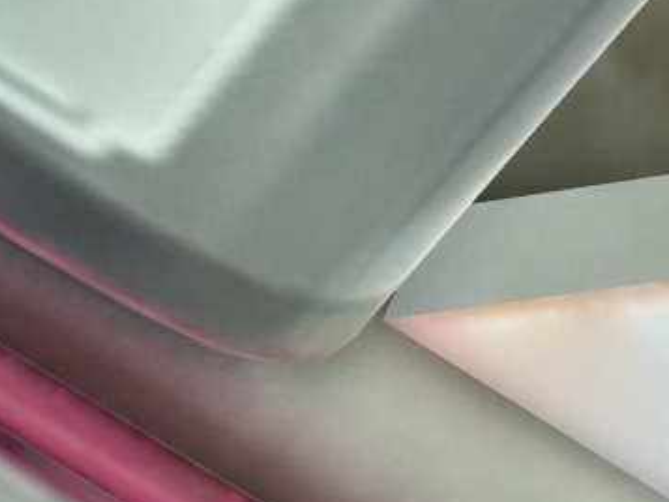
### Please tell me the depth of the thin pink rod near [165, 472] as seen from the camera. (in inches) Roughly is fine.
17

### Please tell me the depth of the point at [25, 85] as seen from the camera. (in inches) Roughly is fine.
17

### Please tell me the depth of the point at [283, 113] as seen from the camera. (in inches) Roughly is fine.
17

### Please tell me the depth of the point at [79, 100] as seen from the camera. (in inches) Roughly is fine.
17

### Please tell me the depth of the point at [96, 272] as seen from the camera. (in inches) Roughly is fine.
18

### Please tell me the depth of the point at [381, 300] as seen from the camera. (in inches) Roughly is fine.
18

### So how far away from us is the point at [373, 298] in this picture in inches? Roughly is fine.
18

